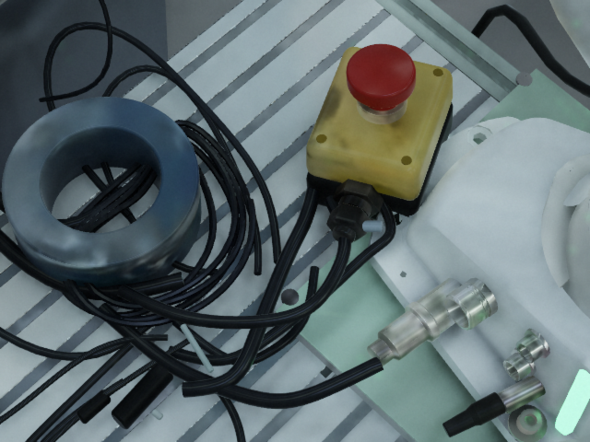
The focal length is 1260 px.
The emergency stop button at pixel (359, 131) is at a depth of 74.5 cm.
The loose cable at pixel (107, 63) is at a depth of 73.5 cm.
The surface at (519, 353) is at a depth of 67.7 cm.
